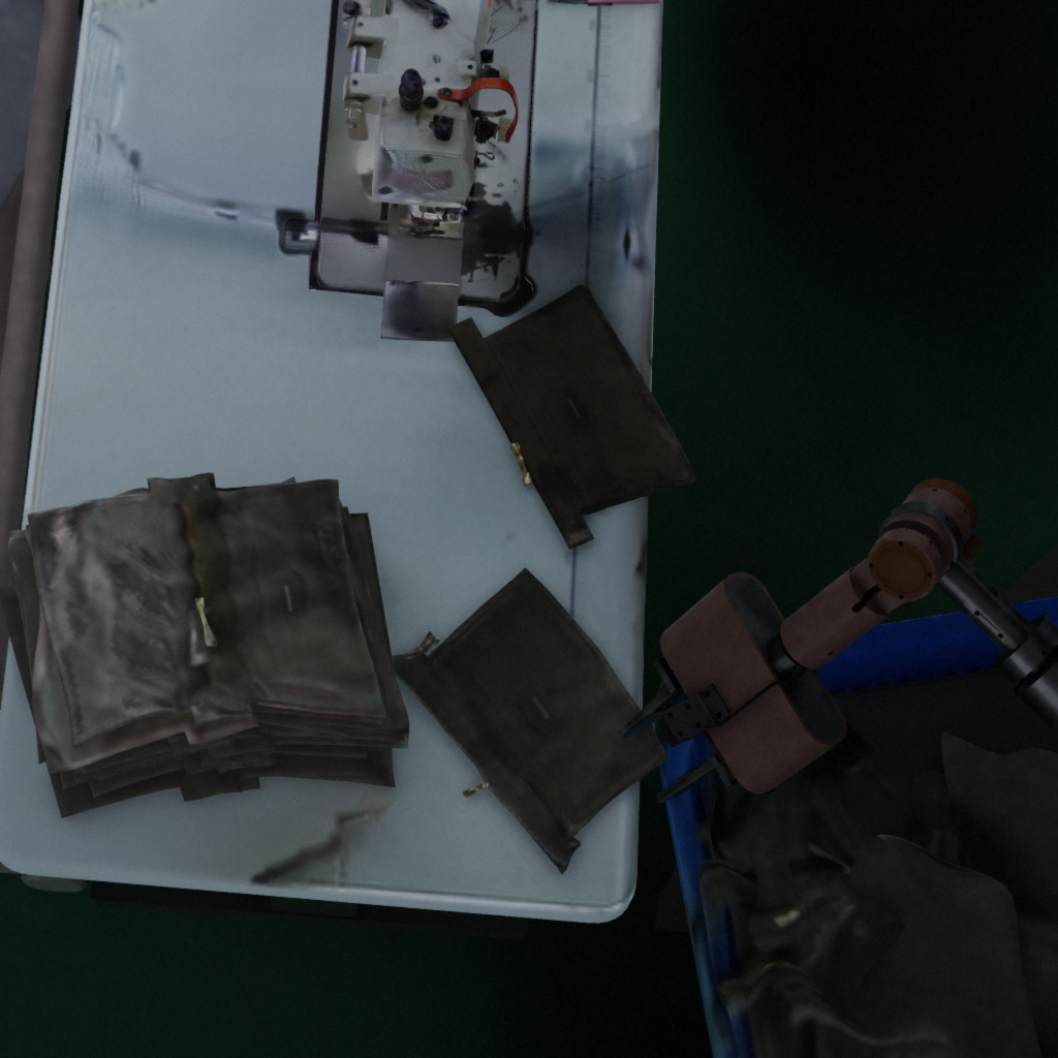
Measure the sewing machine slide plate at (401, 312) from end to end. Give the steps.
Real span ≈ 6.4 cm
Edge pixels: (382, 309), (457, 313)
Apparent span = √((457 - 382)² + (313 - 309)²) = 75 px
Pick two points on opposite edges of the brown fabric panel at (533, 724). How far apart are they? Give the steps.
Real span ≈ 19.1 cm
Edge pixels: (464, 623), (595, 815)
Apparent span = √((595 - 464)² + (815 - 623)²) = 232 px
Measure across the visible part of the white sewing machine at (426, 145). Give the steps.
Real span ≈ 17.6 cm
Edge pixels: (327, 141), (527, 151)
Apparent span = √((527 - 327)² + (151 - 141)²) = 200 px
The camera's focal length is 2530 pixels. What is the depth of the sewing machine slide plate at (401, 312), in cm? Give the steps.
Distance = focal length · real span / apparent span = 2530 · 6.4 / 75 = 215.9 cm
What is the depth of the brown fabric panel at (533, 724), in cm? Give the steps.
Distance = focal length · real span / apparent span = 2530 · 19.1 / 232 = 208.3 cm
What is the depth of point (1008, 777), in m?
2.103
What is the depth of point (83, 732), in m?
1.881
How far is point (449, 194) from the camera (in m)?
2.044
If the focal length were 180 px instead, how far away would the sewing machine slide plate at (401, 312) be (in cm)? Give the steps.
Distance = focal length · real span / apparent span = 180 · 6.4 / 75 = 15.4 cm
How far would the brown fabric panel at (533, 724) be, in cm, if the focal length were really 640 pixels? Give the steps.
Distance = focal length · real span / apparent span = 640 · 19.1 / 232 = 52.7 cm
